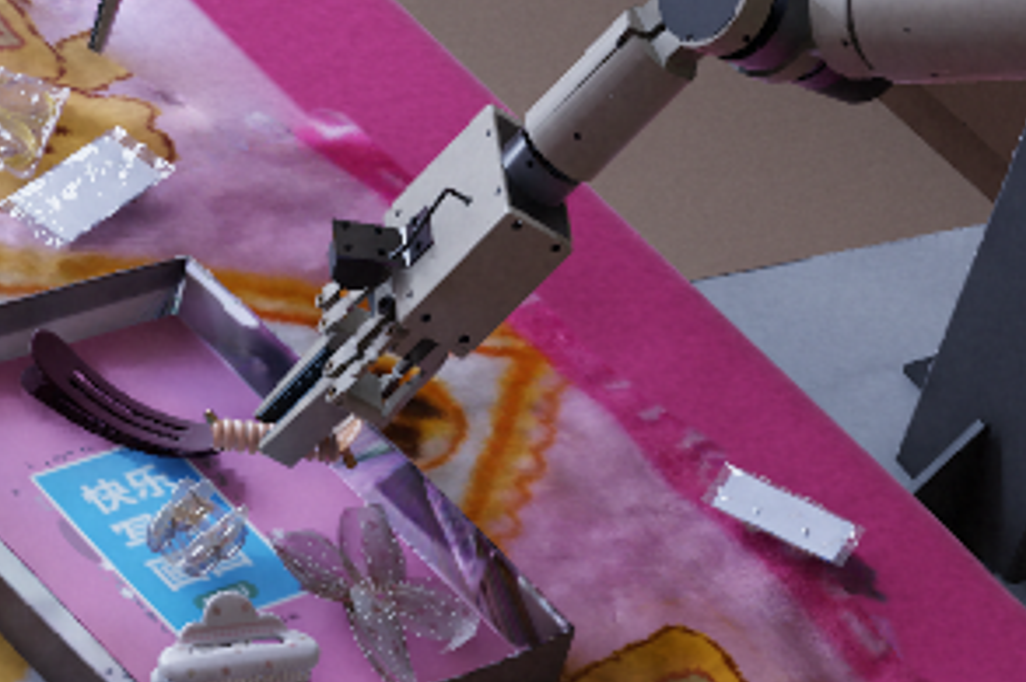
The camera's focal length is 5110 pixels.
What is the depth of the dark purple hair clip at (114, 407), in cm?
252.9
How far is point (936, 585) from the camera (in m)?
2.610
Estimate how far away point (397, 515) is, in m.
2.521
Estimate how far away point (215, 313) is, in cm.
258.1
